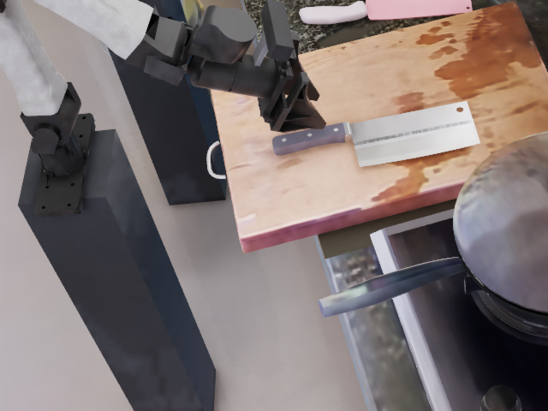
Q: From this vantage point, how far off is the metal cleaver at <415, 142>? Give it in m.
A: Roughly 1.56 meters.
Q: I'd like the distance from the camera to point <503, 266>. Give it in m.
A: Roughly 1.27 meters.
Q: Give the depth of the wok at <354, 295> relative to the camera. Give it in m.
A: It's about 1.28 meters away.
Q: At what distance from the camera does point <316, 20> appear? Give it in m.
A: The depth is 1.79 meters.
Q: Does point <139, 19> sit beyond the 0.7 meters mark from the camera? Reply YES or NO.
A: YES
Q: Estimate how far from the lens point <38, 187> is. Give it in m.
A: Approximately 1.68 meters.
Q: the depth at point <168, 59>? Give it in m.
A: 1.42 meters.
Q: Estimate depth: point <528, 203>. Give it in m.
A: The camera is 1.30 meters from point <528, 203>.
